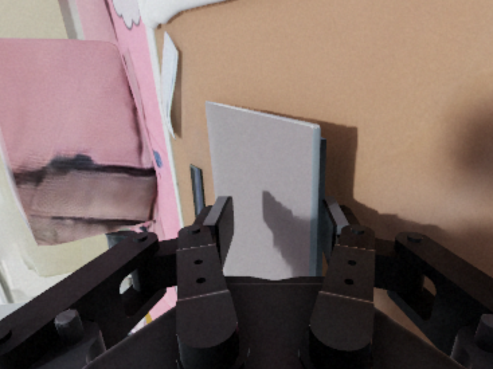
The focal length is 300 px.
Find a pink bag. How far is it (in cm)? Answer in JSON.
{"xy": [66, 196], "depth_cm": 47.1}
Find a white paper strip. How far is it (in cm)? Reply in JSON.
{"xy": [171, 67], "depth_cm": 32.8}
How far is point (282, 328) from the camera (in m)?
0.069
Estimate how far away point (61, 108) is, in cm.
48.5
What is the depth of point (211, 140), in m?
0.265
